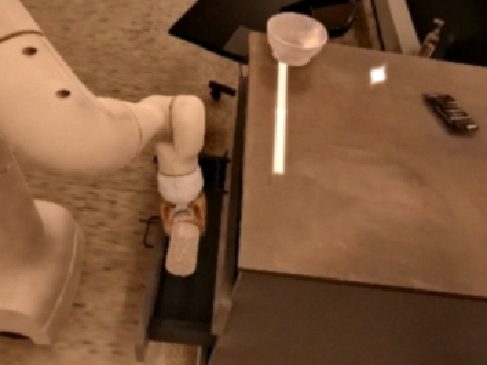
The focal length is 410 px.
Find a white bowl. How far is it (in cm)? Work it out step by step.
Position in the image: (290, 46)
Endpoints: (268, 39), (327, 39)
Size in pixels = 327 - 268 = 59 px
True size ≈ 12.8 cm
Distance = focal length × true size / size in pixels = 410 × 12.8 / 59 = 88.9 cm
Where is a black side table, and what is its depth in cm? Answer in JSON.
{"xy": [209, 28], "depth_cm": 129.1}
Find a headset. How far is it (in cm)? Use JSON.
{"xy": [300, 6], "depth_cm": 127.6}
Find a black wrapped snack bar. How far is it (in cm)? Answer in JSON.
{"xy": [446, 109], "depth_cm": 84.4}
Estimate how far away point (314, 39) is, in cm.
91.3
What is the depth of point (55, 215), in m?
1.261
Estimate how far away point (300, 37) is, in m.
0.930
